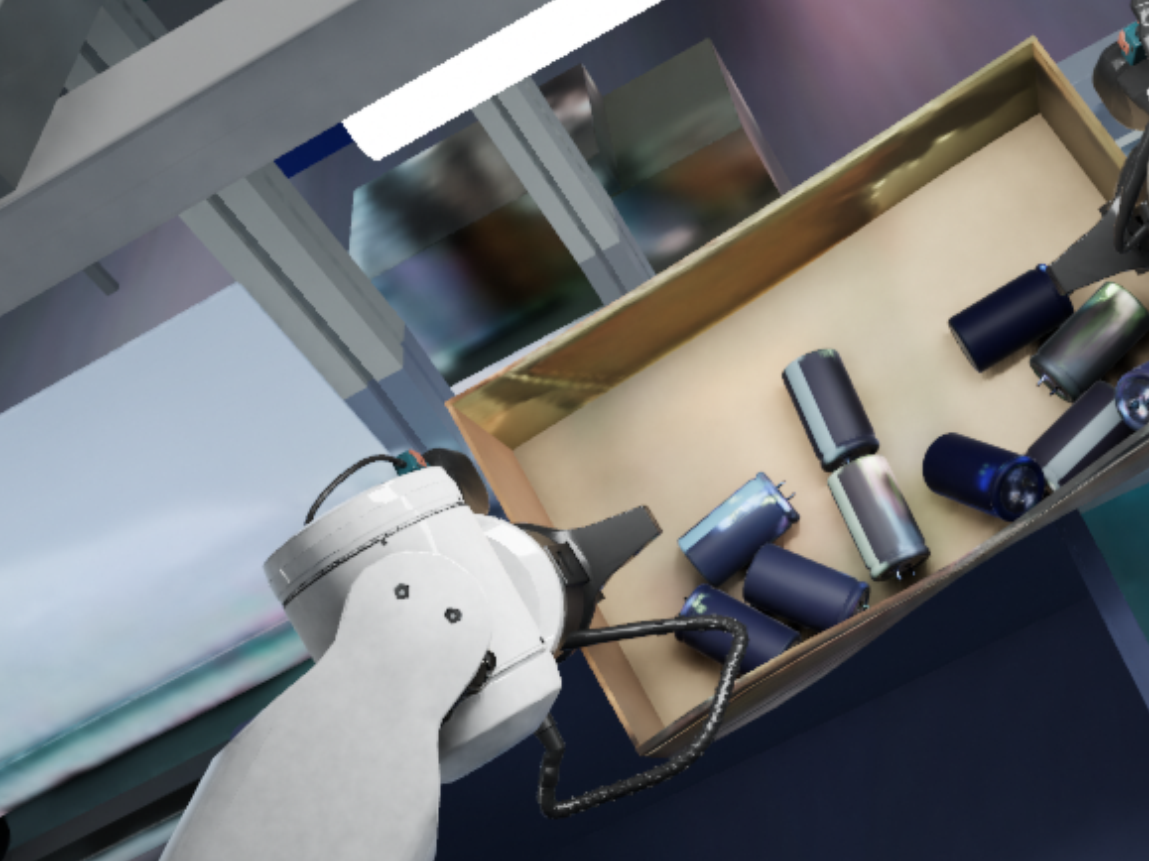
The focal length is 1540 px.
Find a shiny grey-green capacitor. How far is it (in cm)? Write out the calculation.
Position in the image: (1068, 371)
Edges: (1046, 386), (1134, 297)
Span in the image = √((1134 − 1046)² + (386 − 297)²) = 125 px
Real span ≈ 6.9 cm
Distance from the camera = focal length × real span / span in the image = 1540 × 6.9 / 125 = 85.0 cm
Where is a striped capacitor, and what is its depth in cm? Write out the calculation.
Position in the image: (745, 520)
Edges: (694, 566), (782, 493)
Span in the image = √((782 − 694)² + (566 − 493)²) = 114 px
Real span ≈ 6.2 cm
Distance from the camera = focal length × real span / span in the image = 1540 × 6.2 / 114 = 83.8 cm
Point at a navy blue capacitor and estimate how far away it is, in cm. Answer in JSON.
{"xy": [1030, 316], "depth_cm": 83.6}
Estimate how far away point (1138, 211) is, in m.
0.68
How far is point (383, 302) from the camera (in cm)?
128.7
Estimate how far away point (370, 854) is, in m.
0.50
